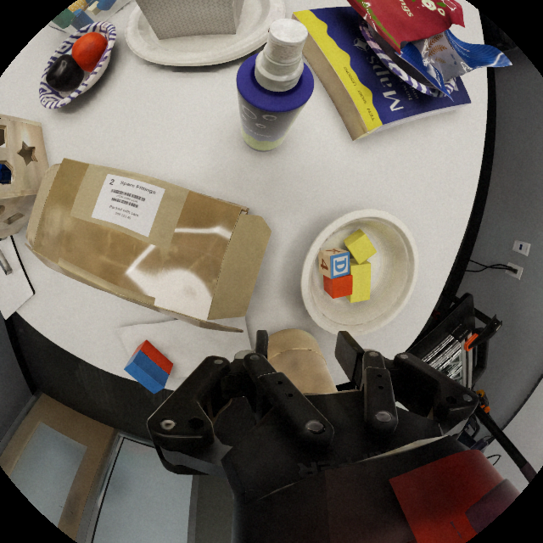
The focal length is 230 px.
[request] Camera distance of the long blue block at (153, 374)?
[reply] Approximately 10.7 inches
[request] Camera distance of pixel (321, 251)?
[reply] Approximately 10.8 inches
[request] Camera distance of the blue chip bag at (419, 58)?
[reply] Approximately 5.5 inches
